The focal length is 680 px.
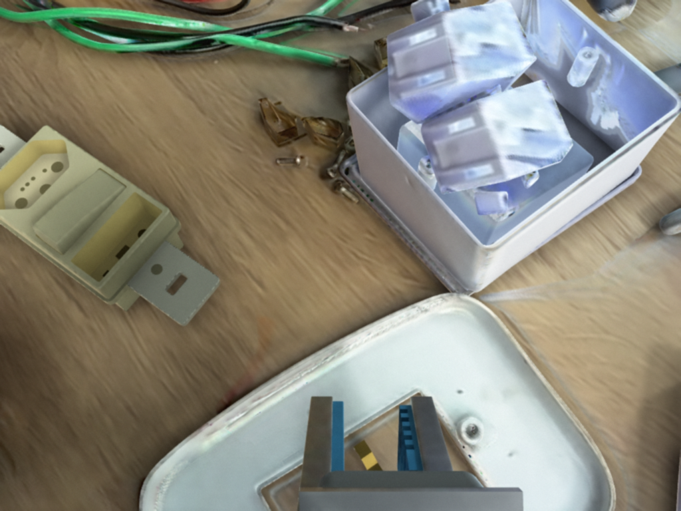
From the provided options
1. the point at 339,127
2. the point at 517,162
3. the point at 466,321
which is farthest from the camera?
the point at 339,127

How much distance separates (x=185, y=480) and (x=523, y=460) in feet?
0.35

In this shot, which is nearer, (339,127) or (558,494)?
(558,494)

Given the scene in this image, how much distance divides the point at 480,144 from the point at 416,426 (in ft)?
0.25

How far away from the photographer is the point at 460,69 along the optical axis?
183mm

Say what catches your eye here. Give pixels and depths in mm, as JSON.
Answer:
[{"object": "whitish plastic blocks", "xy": [435, 88], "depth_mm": 182}, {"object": "small brass contact", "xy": [370, 459], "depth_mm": 211}]

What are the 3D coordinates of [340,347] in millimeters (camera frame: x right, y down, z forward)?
(0, 30, 221)

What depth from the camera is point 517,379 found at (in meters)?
0.22

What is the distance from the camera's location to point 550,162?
0.619 feet

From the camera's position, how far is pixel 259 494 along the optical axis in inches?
8.14

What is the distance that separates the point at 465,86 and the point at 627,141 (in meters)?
0.09

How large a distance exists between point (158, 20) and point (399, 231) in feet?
0.42

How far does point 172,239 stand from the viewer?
23.1cm

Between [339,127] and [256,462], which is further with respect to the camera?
[339,127]

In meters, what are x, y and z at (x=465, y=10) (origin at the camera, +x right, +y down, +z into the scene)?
(0.036, -0.070, 0.194)

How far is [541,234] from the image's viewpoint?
0.22 metres

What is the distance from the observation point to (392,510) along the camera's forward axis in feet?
0.27

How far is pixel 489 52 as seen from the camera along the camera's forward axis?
0.628 feet
